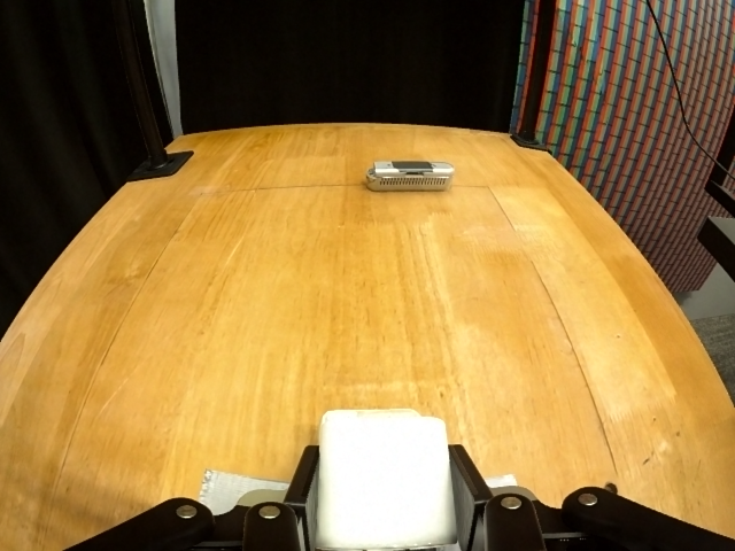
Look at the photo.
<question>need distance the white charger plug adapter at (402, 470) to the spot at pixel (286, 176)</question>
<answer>Looks like 330 mm.</answer>
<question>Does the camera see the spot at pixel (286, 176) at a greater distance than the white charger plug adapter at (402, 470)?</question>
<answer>yes</answer>
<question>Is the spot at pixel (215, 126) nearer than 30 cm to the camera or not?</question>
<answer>no</answer>
